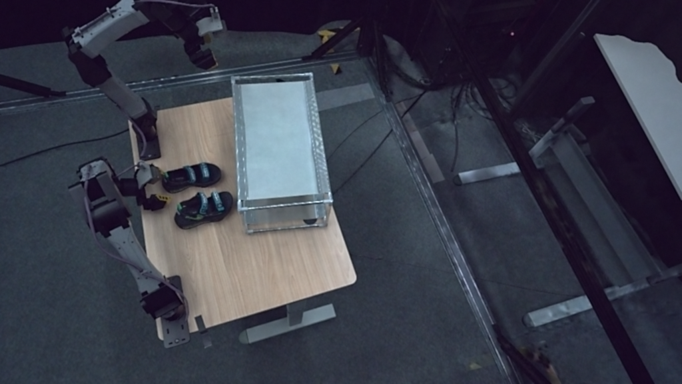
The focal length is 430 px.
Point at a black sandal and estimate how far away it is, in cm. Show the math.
Pixel: (176, 182)
Endpoints: (161, 183), (221, 171)
Size in pixels = sqrt((221 - 161)^2 + (183 - 171)^2) = 61 px
Real size ≈ 18.9 cm
Distance = focal length * real size / size in pixels = 430 * 18.9 / 61 = 133.2 cm
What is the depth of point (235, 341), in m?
1.814
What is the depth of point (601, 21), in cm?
186.2
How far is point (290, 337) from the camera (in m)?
1.847
